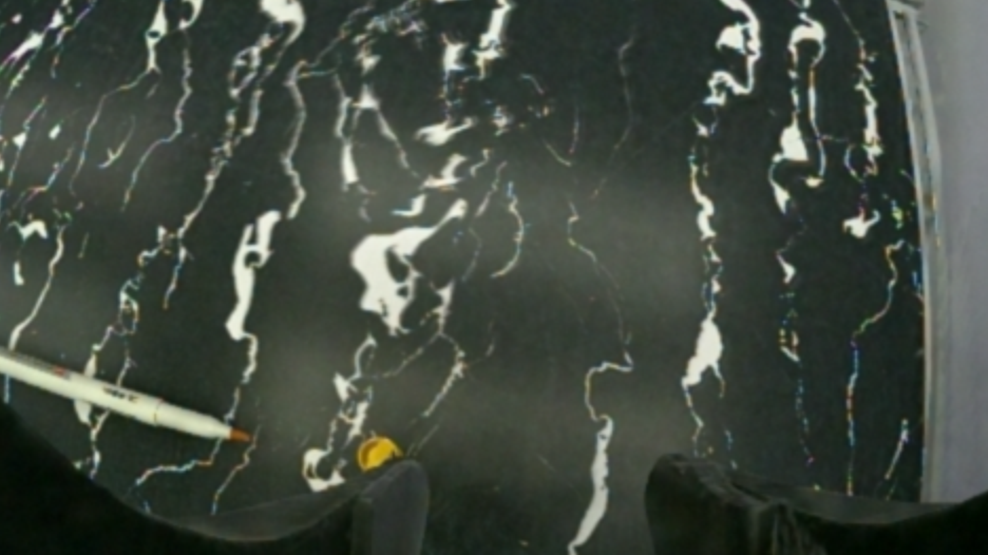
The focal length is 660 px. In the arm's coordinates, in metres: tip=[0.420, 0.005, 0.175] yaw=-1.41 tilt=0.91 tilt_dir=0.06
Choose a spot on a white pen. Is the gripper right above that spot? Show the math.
White pen: pixel (47, 372)
Going straight down, the gripper lands at: (493, 457)
Gap right in the image ≈ -0.175 m
Gap up in the image ≈ 0.018 m
Image right, in the arm's axes = (cos(yaw), sin(yaw)) = (cos(-1.41), sin(-1.41)) = (0.160, -0.987)
Image up, in the arm's axes = (-sin(yaw), cos(yaw)) = (0.987, 0.160)
Move = gap right * image right + gap up * image up = -0.175 * (0.160, -0.987) + 0.018 * (0.987, 0.160) = (-0.010, 0.176) m
New position = tip + move = (0.420, 0.005) + (-0.010, 0.176) = (0.410, 0.181) m
Distance to move = sqrt((-0.010)^2 + 0.176^2) = 0.176 m
Lined up (within 0.02 m)? 0.176 >= 0.02, so no
